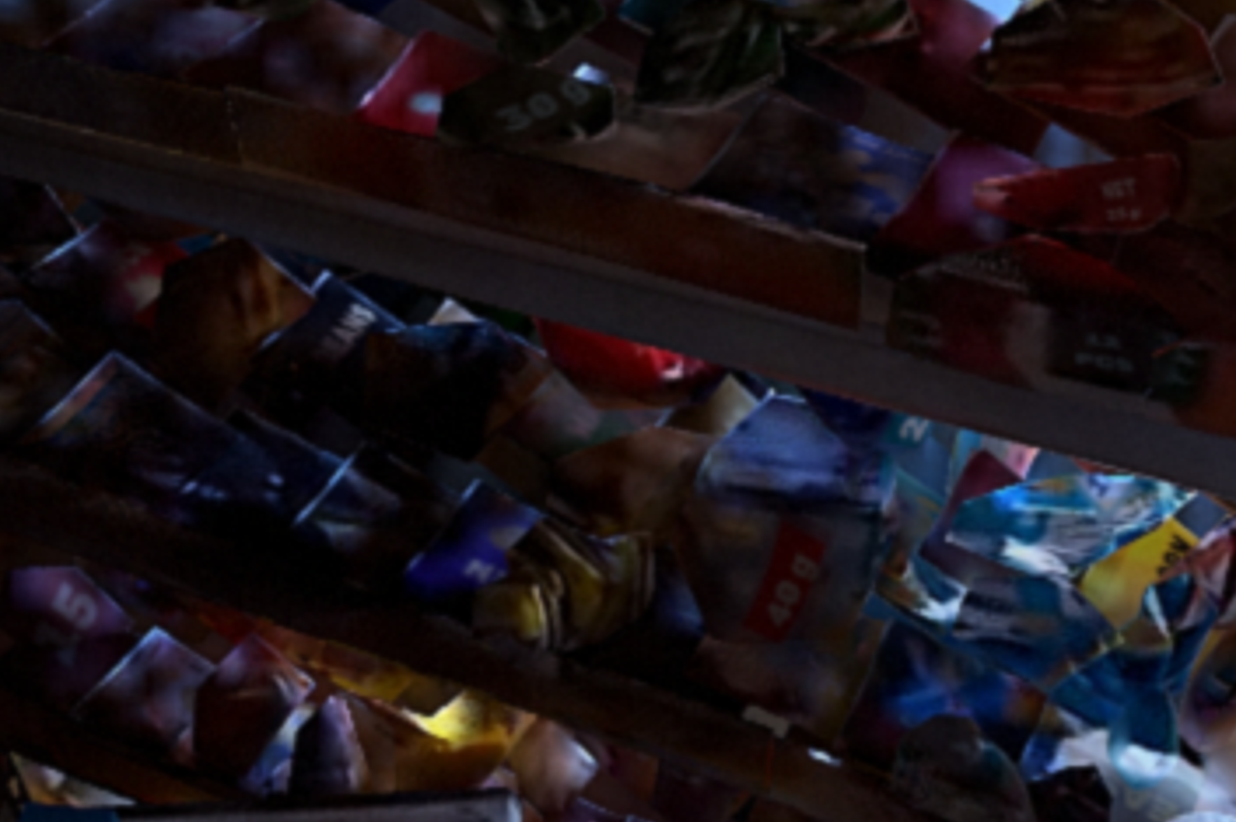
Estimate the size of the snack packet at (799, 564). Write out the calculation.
Real size ≈ 13.6 cm
Edges: (704, 461), (853, 622)
Size in pixels = √((853 - 704)² + (622 - 461)²) = 219 px
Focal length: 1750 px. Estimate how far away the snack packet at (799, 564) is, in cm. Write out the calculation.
Depth = focal length × real size / size in pixels = 1750 × 13.6 / 219 = 108.7 cm
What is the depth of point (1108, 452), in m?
0.81
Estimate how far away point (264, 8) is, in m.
0.96
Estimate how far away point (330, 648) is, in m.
1.43
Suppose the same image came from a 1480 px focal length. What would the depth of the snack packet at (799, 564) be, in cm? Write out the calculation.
Depth = focal length × real size / size in pixels = 1480 × 13.6 / 219 = 91.9 cm
